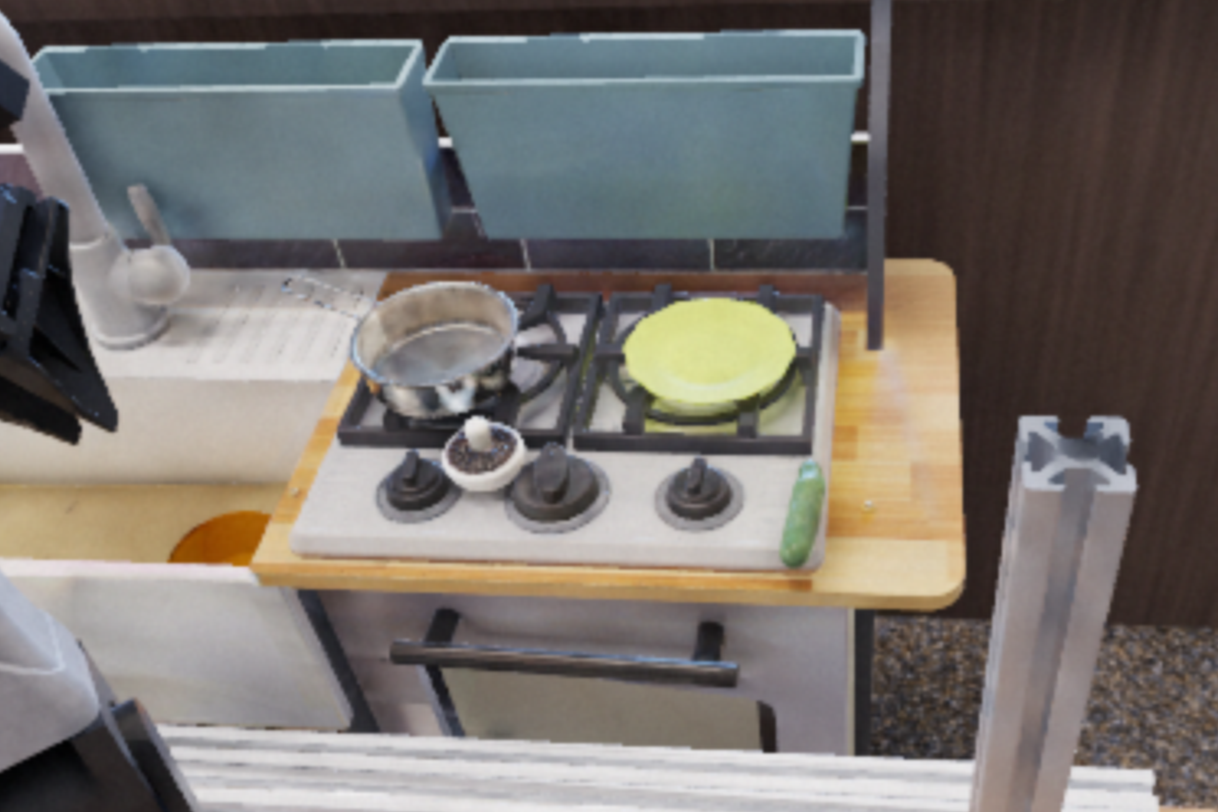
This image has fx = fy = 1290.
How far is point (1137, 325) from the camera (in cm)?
102.7
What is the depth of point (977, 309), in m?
1.033
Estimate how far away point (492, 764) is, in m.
0.583
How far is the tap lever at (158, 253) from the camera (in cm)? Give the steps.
Real span ≈ 6.0 cm
Edge pixels: (158, 209), (158, 304)
Span in pixels = 304 - 209 = 95 px
Depth = focal length * real span / span in pixels = 1290 * 6.0 / 95 = 81.5 cm
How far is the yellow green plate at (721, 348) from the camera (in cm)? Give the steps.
Real span ≈ 9.6 cm
Edge pixels: (625, 363), (791, 339)
Span in pixels = sqrt((791 - 625)^2 + (363 - 339)^2) = 168 px
Depth = focal length * real span / span in pixels = 1290 * 9.6 / 168 = 73.7 cm
